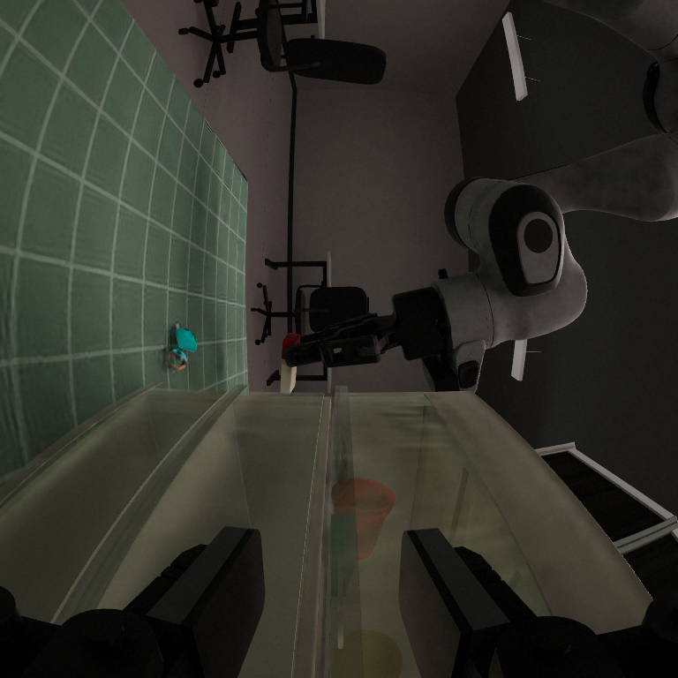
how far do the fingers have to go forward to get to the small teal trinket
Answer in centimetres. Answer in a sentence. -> Counting only the direction the gripper points, the small teal trinket is ahead of the jaw tips by 19.8 cm.
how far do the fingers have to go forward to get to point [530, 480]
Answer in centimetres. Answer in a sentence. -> Counting only the direction the gripper points, point [530, 480] is ahead of the jaw tips by 5.2 cm.
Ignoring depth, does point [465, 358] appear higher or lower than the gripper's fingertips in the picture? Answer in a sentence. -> Point [465, 358] is higher in the picture.
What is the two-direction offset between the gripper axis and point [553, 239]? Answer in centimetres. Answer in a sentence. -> Aligning the claw with point [553, 239] in gripper coordinates takes 20.4 cm right and 16.8 cm up.
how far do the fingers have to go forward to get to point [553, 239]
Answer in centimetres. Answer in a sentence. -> Counting only the direction the gripper points, point [553, 239] is ahead of the jaw tips by 20.1 cm.
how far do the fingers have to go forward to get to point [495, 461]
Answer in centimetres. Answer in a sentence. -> Counting only the direction the gripper points, point [495, 461] is ahead of the jaw tips by 6.7 cm.
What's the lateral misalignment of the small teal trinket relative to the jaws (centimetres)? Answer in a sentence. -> Relative to the jaws, the side-to-side position of the small teal trinket is 12.4 cm left.
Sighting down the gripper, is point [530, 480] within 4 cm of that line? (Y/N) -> N
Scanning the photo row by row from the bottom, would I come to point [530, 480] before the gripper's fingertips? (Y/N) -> N.
